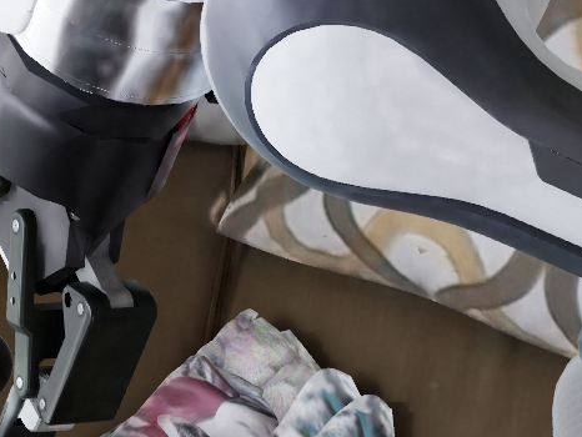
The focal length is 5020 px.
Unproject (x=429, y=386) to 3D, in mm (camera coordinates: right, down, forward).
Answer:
(84, 102, 3057)

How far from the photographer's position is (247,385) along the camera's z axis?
3056 millimetres

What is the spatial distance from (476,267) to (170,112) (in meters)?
1.299

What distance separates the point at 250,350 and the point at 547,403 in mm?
187

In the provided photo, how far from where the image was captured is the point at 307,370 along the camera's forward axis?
305.8cm

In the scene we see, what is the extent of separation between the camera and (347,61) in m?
1.575

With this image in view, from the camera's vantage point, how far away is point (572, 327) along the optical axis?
300.9cm

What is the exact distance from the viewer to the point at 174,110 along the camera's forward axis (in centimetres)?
174.2

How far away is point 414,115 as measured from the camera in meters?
1.583

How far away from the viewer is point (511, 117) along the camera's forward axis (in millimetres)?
1585

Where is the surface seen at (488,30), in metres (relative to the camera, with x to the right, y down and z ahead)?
(0.062, -0.059, 1.579)

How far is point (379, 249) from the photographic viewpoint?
10.072ft

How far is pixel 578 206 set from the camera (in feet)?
5.261

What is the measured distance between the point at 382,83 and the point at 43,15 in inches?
6.90

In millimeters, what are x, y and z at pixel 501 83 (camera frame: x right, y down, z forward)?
(66, -43, 1582)

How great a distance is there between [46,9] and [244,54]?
0.136 metres
